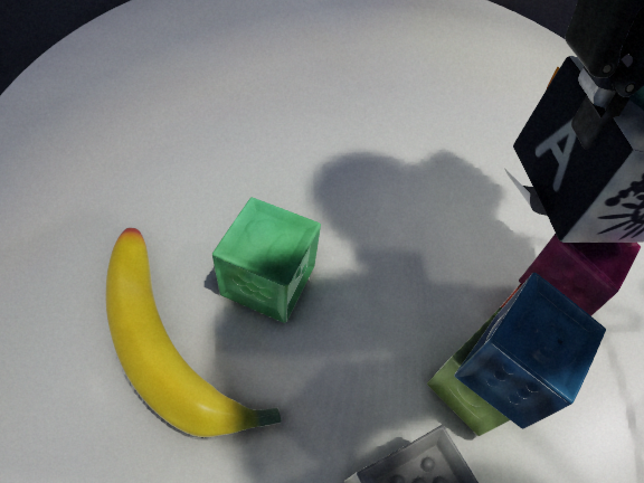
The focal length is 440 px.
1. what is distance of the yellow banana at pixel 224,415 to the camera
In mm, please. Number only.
239
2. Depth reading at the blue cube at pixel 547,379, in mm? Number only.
185
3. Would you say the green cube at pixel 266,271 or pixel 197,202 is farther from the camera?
pixel 197,202
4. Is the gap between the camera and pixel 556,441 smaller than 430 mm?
yes
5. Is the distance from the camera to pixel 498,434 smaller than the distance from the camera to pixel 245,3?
yes
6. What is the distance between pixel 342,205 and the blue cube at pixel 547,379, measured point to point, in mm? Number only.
235
